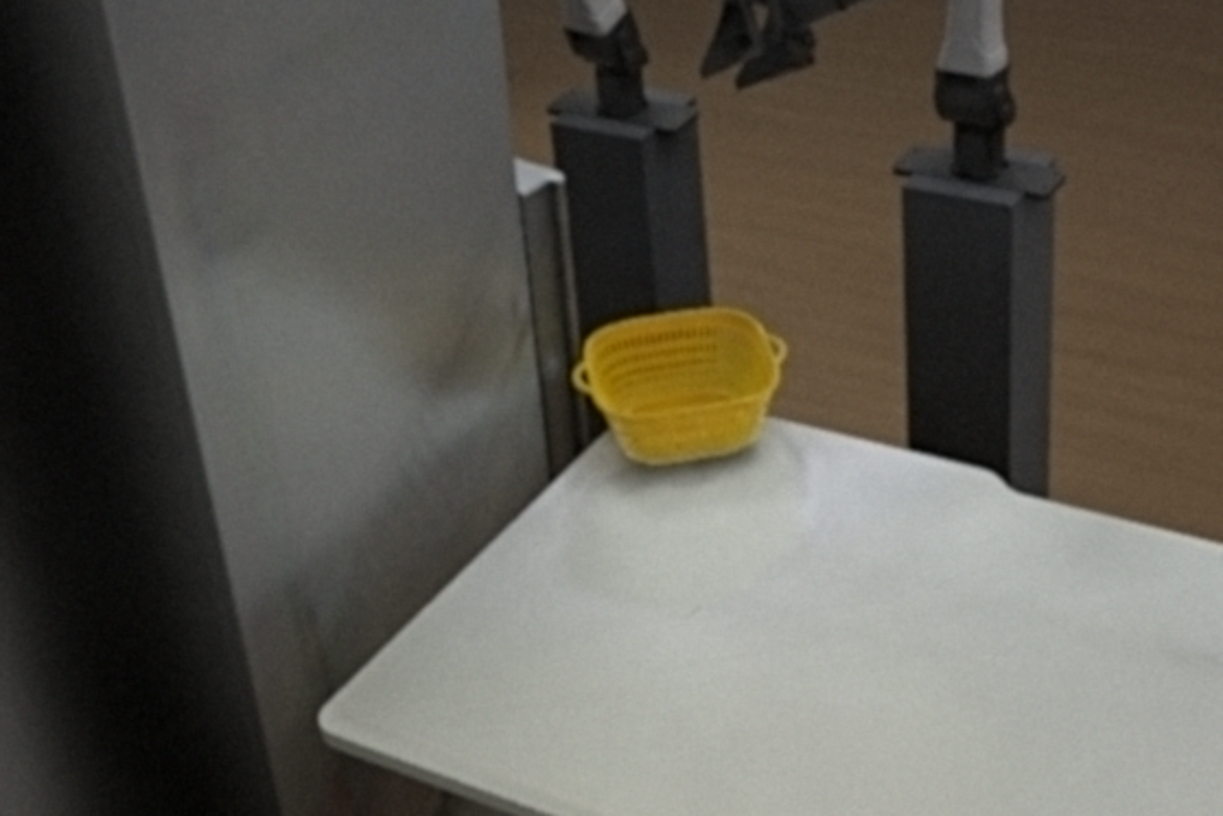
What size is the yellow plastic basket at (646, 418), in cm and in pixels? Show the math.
Real size ~ 19.5 cm
Edge pixels: (595, 400), (778, 369)
Apparent size = sqrt((778 - 595)**2 + (400 - 369)**2) = 186 px
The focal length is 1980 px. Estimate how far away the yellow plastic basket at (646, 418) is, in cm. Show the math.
Distance = focal length * real size / apparent size = 1980 * 19.5 / 186 = 207.6 cm
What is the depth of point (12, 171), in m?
1.632
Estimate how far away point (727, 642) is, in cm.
182.2
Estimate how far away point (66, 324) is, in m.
1.698
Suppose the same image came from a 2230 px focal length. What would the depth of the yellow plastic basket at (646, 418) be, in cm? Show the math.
Distance = focal length * real size / apparent size = 2230 * 19.5 / 186 = 233.8 cm
